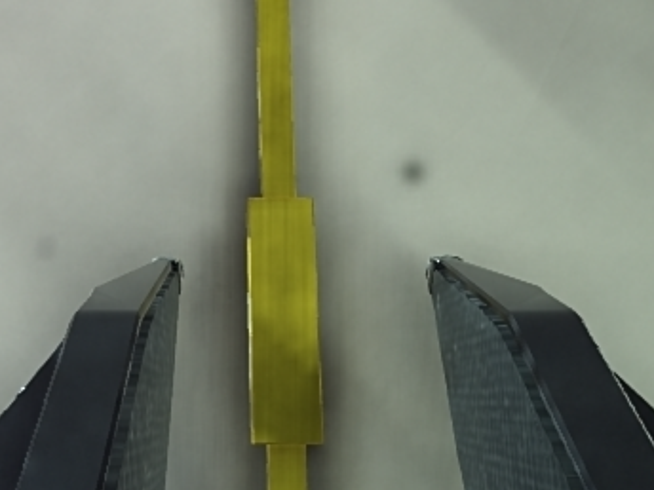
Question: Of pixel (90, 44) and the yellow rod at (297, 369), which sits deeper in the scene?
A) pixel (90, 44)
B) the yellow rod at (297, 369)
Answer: A) pixel (90, 44)

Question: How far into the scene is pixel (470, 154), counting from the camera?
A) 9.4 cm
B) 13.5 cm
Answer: B) 13.5 cm

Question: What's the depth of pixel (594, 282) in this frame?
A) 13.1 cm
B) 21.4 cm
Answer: A) 13.1 cm

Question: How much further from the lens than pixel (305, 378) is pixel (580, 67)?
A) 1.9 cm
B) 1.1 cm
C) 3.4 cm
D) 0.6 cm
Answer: C) 3.4 cm

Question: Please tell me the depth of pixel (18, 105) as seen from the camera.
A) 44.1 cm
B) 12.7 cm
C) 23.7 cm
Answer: B) 12.7 cm

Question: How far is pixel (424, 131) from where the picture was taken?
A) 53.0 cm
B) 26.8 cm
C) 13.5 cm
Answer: C) 13.5 cm

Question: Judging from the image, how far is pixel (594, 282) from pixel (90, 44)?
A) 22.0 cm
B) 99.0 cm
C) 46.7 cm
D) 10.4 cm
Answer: D) 10.4 cm

